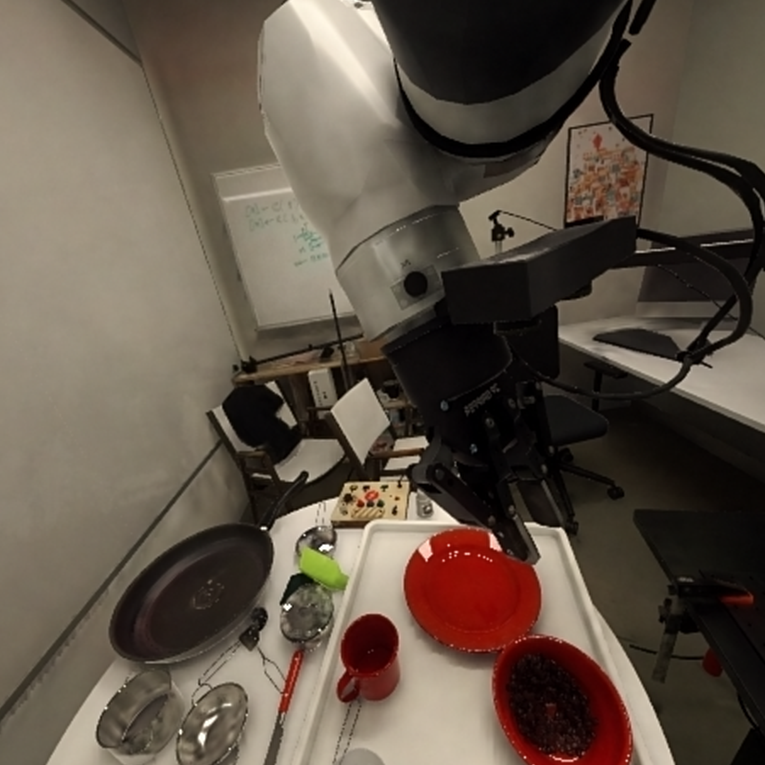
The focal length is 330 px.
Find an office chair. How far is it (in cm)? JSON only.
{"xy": [562, 428], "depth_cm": 157.8}
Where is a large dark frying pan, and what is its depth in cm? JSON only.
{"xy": [153, 606], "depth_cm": 71.6}
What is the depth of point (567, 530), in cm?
157.6
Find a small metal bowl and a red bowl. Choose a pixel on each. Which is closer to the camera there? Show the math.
Small metal bowl: at (195, 740), depth ≈ 48.9 cm
Red bowl: at (616, 745), depth ≈ 40.5 cm
Compare the depths: 40.5 < 48.9
Closer: red bowl
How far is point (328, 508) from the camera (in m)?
0.93
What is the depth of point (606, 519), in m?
1.64
